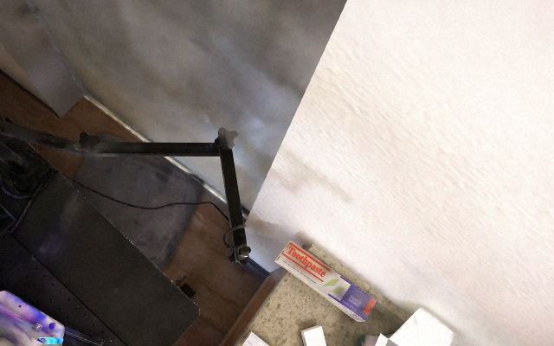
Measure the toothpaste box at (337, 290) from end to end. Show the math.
True span ≈ 22.6 cm
Endpoints: (281, 251), (370, 313)
Span in the image = √((370 − 281)² + (313 − 251)²) = 108 px
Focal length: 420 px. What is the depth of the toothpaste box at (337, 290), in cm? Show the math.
Depth = focal length × true span / span in the image = 420 × 22.6 / 108 = 87.9 cm
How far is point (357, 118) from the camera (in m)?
0.44
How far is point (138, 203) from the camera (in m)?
1.79
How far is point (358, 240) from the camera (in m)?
0.74
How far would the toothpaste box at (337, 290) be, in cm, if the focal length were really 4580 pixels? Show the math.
Depth = focal length × true span / span in the image = 4580 × 22.6 / 108 = 958.4 cm
